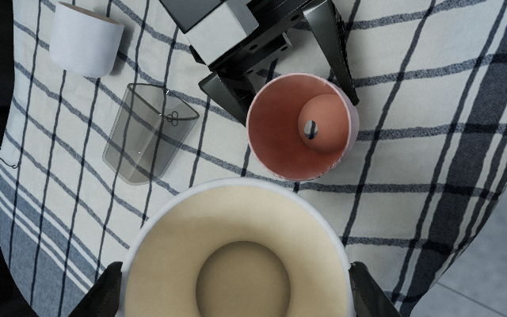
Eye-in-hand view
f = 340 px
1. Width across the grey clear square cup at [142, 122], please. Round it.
7 cm
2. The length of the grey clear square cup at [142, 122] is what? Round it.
11 cm
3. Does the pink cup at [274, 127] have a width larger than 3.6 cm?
yep
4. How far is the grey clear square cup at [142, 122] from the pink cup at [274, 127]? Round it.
13 cm
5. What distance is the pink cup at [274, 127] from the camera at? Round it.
29 cm
